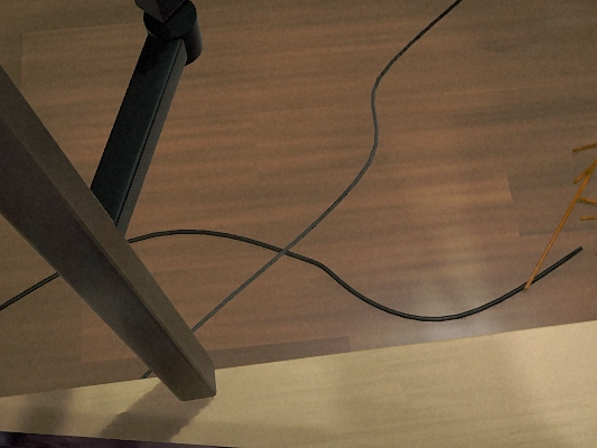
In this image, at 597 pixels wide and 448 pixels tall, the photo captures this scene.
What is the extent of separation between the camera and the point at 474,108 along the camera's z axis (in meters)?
1.757

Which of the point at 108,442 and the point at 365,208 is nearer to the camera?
the point at 108,442

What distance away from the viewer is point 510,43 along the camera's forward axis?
1818 millimetres

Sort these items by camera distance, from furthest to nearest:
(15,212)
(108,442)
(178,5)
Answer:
1. (108,442)
2. (178,5)
3. (15,212)

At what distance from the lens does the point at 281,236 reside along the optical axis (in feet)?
5.427

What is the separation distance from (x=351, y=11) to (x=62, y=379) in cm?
89.5

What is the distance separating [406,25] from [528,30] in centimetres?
23.9

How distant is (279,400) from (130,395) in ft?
0.383

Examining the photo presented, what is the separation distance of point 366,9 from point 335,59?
13.6 centimetres

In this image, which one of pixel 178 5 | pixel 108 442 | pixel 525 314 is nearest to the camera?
pixel 178 5

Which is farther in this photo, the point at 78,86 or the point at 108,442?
the point at 78,86

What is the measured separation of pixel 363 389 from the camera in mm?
731

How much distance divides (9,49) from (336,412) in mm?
1359

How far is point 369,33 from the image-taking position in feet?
6.029

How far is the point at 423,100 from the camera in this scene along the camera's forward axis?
176.8cm

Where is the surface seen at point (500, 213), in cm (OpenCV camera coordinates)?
(35.9, -1.9, 166.2)

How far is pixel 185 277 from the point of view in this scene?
162.6 cm

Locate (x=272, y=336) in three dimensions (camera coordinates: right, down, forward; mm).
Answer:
(-43, 189, 1576)

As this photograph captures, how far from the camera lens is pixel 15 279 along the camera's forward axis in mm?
1634

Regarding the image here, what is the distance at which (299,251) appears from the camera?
1.641 metres

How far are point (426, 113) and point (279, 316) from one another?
484 millimetres

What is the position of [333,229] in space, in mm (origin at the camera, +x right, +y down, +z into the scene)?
(62, 9, 1658)

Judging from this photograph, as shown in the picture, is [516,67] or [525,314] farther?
[516,67]
